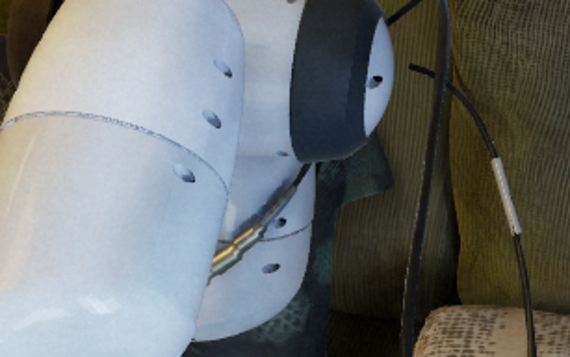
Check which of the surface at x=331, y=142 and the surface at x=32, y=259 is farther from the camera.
the surface at x=331, y=142
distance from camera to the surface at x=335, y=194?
approx. 135 centimeters
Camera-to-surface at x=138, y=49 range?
approx. 58 centimeters
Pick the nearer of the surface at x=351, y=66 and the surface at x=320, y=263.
the surface at x=351, y=66
